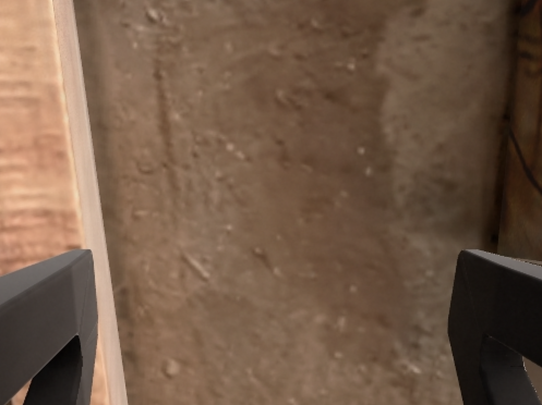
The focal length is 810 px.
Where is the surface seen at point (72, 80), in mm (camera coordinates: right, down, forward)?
(-65, -40, 265)

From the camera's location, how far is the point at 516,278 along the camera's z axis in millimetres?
98

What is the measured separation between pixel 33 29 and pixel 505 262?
0.168 meters

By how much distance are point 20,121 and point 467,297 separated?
6.08 inches

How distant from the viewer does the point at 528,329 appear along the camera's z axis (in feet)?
0.311

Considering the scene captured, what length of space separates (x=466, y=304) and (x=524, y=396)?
15 millimetres

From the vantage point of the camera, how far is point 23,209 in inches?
9.00

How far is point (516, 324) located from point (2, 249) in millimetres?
167

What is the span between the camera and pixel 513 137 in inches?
12.25

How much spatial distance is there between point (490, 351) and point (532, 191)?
0.185 metres

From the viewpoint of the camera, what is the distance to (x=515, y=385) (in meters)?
0.108

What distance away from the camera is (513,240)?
0.984 feet

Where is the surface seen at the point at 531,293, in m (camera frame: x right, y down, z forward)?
(0.029, 0.010, 0.094)

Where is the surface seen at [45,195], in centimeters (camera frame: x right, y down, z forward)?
(-6.5, -0.2, 23.0)

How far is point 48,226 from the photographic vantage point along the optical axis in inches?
9.04

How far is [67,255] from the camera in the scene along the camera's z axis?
10.8 centimetres

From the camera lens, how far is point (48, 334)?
0.089m
